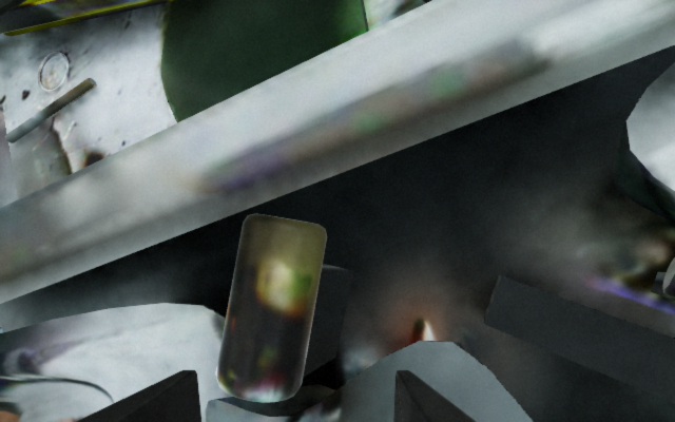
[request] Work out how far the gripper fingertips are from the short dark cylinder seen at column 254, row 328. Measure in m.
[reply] 0.023 metres
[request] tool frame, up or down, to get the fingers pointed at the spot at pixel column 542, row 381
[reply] down
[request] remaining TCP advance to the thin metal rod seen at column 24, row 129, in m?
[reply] 0.162 metres
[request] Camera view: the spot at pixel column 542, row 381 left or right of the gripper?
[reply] right
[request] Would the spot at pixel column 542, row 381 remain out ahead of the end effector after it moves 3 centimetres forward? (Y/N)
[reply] Y
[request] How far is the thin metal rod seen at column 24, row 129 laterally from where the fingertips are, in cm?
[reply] left by 16.7 centimetres
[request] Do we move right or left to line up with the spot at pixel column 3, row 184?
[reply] left
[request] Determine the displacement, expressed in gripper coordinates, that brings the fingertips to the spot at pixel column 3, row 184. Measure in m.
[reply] left by 0.181 metres, up by 0.016 metres, forward by 0.157 metres
